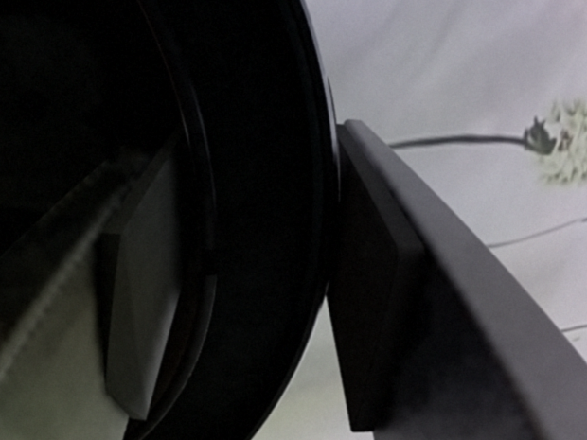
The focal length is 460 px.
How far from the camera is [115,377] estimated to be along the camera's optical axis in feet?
0.148

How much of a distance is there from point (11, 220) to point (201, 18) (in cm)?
16.0

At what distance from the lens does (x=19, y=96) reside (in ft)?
0.512

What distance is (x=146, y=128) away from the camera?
0.073 metres

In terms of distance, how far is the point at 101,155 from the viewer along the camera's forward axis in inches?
6.54

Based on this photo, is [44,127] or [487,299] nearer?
[487,299]

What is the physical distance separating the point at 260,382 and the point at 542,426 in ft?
0.244

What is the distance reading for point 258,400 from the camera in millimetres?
95

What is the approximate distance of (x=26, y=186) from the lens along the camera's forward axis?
0.169 meters

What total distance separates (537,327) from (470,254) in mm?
12

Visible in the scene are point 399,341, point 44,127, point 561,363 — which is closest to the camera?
point 561,363

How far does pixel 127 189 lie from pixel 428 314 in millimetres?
36

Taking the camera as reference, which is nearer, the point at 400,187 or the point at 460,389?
the point at 460,389

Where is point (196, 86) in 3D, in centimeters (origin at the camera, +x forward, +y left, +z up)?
(6.3, 1.4, 1.9)

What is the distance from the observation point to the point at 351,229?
6.5cm

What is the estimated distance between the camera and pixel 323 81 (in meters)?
0.062

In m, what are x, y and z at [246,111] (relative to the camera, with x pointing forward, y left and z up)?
(0.066, 0.007, 0.016)

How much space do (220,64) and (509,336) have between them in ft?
0.169

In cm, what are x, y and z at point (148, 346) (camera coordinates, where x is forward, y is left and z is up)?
(5.6, 1.9, -1.7)

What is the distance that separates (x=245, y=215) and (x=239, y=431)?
0.175 ft

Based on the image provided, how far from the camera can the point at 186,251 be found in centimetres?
8.7

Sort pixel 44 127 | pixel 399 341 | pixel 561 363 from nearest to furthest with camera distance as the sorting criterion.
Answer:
pixel 561 363, pixel 399 341, pixel 44 127

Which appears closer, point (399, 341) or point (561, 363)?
point (561, 363)
